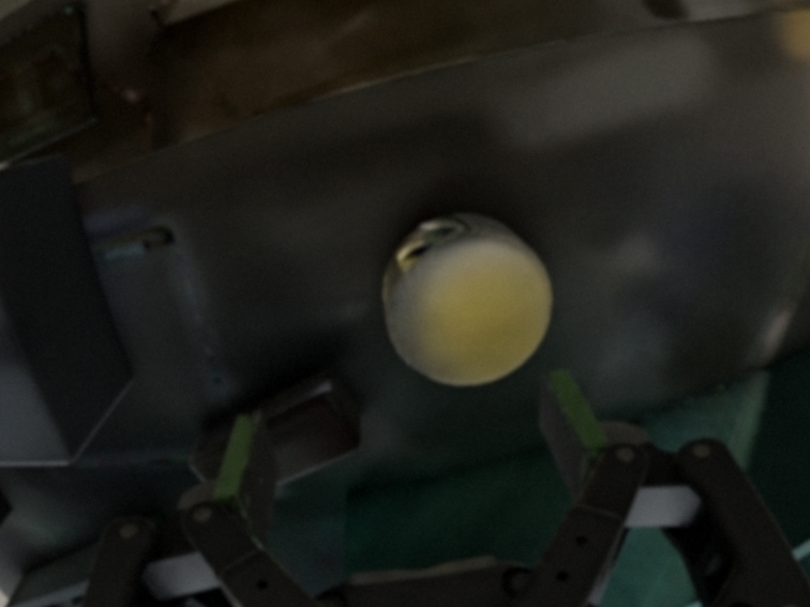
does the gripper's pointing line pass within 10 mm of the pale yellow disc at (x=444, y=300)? nope
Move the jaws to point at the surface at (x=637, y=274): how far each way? right 118 mm and up 14 mm
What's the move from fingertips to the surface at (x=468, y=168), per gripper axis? right 31 mm, up 63 mm and forward 68 mm
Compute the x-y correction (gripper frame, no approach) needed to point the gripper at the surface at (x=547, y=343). right 74 mm and down 20 mm
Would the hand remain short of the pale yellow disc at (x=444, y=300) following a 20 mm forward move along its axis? yep
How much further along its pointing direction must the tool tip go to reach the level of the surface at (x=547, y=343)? about 64 mm
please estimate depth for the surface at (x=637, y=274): about 222 mm
